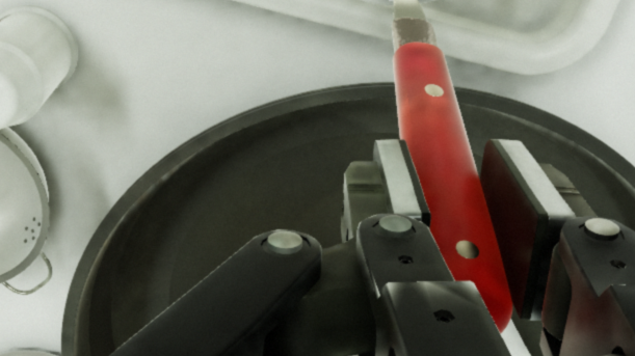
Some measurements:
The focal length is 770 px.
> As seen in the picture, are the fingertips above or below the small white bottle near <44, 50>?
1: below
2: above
1
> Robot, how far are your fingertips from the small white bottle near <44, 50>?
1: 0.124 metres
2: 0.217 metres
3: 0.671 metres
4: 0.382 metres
2
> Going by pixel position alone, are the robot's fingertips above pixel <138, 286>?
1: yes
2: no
1
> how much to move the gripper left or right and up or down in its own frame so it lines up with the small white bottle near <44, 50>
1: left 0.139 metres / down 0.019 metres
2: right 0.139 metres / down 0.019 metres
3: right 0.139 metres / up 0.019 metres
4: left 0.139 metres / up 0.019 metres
1
